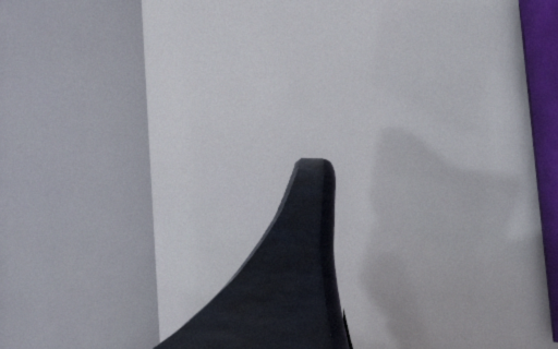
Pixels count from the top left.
point 473,37 depth (from camera): 5.9 inches
point-to-point distance point 288,244–point 403,192: 3.4 inches
point 509,215 depth (from camera): 6.1 inches
true distance point 509,215 to point 473,37: 1.7 inches
depth of point 288,244: 3.5 inches
depth at point 408,67: 6.3 inches
point 403,192 depth estimate: 6.6 inches
point 274,94 depth estimate: 7.3 inches
